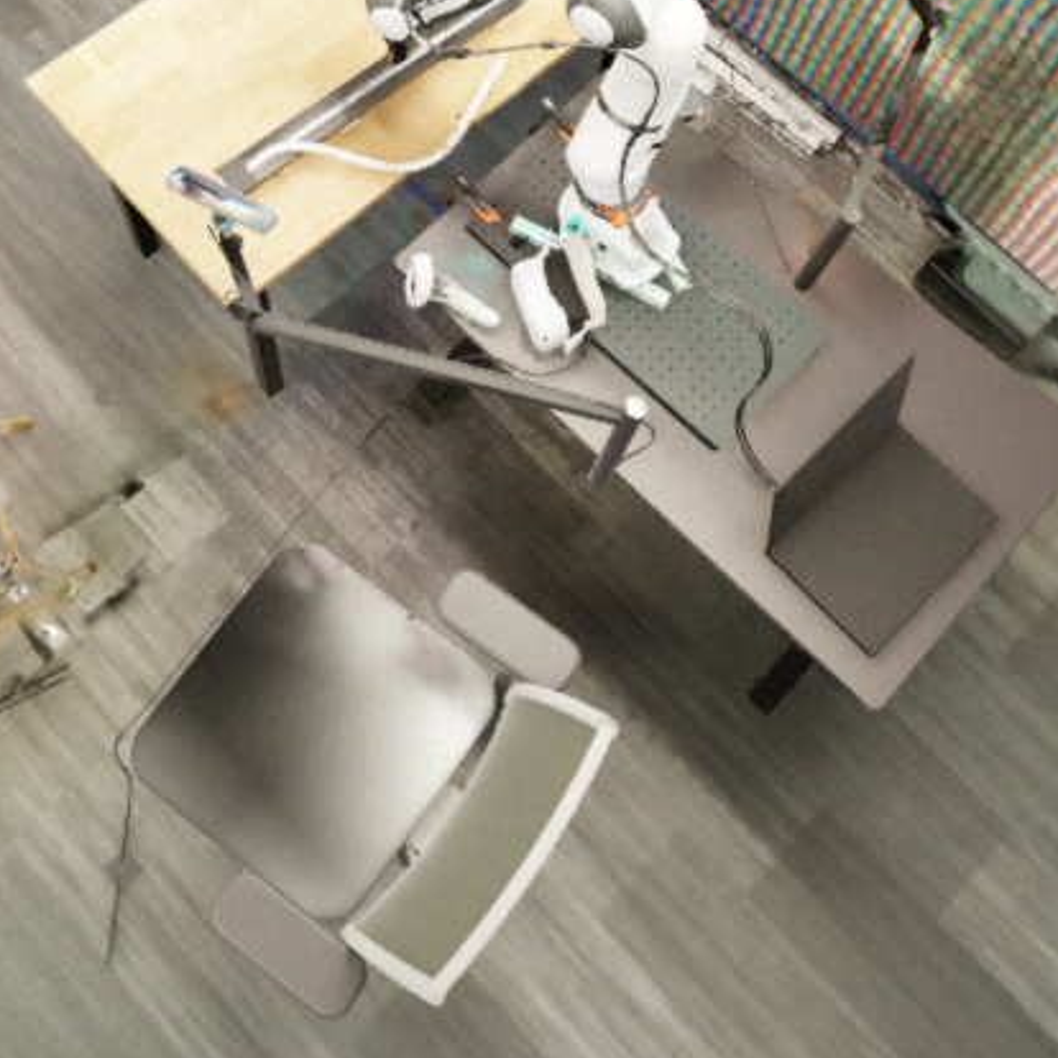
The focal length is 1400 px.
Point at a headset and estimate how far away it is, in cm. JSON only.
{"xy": [558, 279], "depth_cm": 236.9}
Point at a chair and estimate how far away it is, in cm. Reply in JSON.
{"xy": [333, 737], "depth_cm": 233.2}
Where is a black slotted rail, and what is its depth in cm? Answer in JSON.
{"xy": [318, 123], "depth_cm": 252.3}
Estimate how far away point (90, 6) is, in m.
3.49
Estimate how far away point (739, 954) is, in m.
2.77
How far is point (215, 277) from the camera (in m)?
2.45
